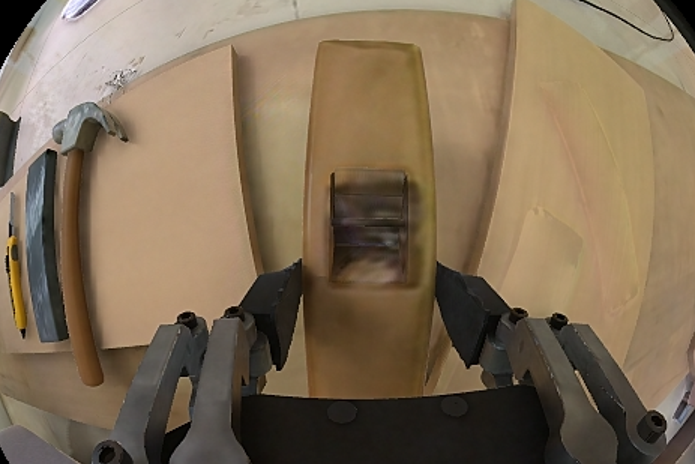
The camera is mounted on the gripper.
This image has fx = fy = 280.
What's the left-right and up-down distance between where the gripper is pointing and the dark rectangular block near (x=44, y=284)?
[A] right: 34 centimeters / down: 3 centimeters
[B] left: 34 centimeters / up: 3 centimeters
[C] left: 34 centimeters / down: 3 centimeters
[D] right: 34 centimeters / up: 3 centimeters
[C]
